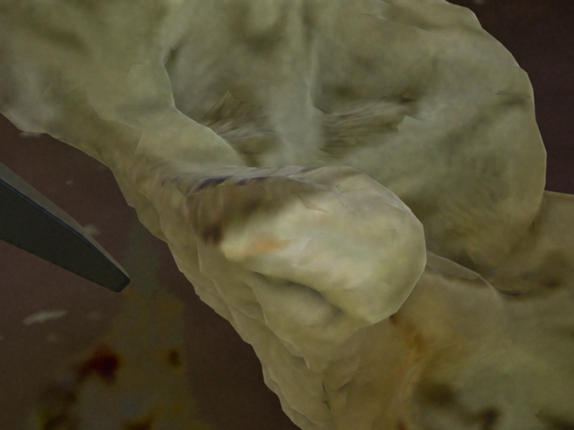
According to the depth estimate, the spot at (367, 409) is 400 mm from the camera.
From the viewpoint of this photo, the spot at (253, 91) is 434 mm away.
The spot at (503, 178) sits 418 mm from the camera.
